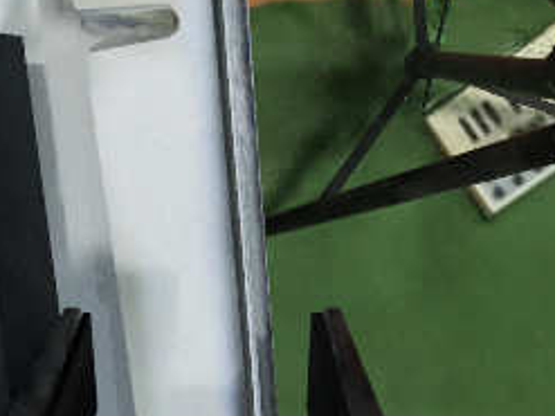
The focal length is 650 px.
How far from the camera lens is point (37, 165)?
16.0cm

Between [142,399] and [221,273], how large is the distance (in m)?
0.045

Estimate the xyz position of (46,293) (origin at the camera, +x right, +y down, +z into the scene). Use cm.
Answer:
(-5.8, 2.1, 16.0)

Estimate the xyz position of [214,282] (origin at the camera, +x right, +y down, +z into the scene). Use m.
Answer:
(-0.019, 0.021, 0.190)

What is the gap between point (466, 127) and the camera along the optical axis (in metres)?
1.047

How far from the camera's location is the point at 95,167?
22.3cm

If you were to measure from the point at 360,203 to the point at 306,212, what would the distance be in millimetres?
116

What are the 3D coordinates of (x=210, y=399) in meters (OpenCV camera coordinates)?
(-0.021, 0.057, 0.199)

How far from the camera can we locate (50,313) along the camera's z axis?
16.3 cm

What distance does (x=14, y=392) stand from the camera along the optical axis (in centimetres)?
13.4

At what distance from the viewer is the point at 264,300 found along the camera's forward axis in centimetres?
18.8

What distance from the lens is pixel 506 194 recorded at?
107.7cm

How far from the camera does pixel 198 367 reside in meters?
0.196

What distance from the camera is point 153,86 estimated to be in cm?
17.5
